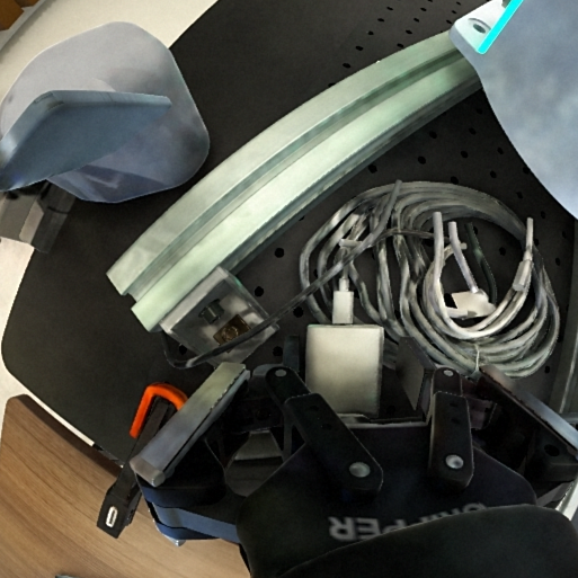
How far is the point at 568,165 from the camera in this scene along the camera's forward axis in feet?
0.356

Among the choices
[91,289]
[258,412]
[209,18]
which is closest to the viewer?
[258,412]

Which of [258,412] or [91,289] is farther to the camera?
[91,289]

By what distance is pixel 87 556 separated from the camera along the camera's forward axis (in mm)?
182

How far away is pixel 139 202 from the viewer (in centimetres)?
20.2

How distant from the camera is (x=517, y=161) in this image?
192 millimetres

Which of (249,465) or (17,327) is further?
(17,327)

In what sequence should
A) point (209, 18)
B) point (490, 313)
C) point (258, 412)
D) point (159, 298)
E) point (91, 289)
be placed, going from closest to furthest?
point (258, 412) → point (159, 298) → point (490, 313) → point (91, 289) → point (209, 18)

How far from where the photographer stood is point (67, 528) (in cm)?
18.5

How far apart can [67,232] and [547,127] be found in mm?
298

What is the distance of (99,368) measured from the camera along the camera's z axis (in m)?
0.191

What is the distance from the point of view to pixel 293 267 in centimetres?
18.5

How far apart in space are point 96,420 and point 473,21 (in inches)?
14.22

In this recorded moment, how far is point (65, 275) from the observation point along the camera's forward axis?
0.197 m

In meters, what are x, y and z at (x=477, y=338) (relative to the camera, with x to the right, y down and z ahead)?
(0.107, 0.025, 0.163)

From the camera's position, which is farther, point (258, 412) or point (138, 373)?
point (138, 373)

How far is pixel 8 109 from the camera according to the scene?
0.340 feet

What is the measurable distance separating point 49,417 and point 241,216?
23.0 cm

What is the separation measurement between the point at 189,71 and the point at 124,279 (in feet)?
0.600

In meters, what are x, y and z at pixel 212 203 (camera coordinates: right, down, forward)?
(-0.036, -0.041, 0.148)

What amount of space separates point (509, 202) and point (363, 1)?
229mm

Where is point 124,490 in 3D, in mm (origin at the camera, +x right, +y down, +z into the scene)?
(-95, 111, 142)

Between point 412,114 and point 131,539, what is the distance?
356 mm
